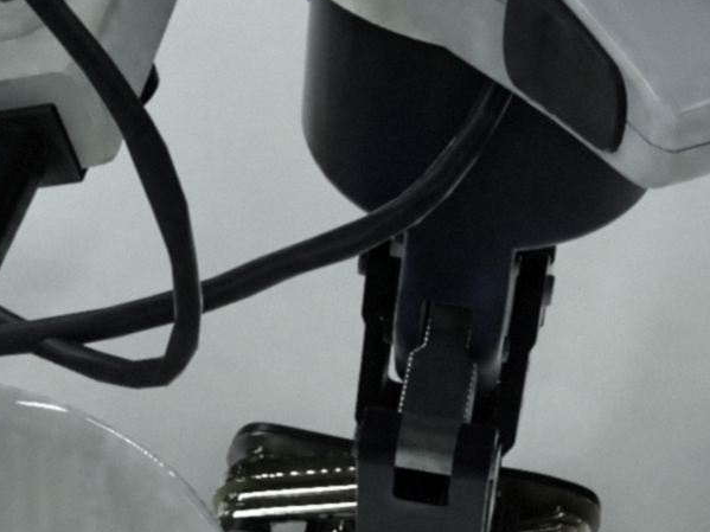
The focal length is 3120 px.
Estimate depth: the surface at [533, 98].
54.8 cm
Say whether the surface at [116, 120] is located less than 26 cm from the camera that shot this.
No
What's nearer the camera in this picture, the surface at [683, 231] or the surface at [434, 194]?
The surface at [434, 194]
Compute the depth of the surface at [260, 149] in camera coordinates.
85.6 cm
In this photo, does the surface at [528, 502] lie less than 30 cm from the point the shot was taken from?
No
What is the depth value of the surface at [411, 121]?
58.8 cm
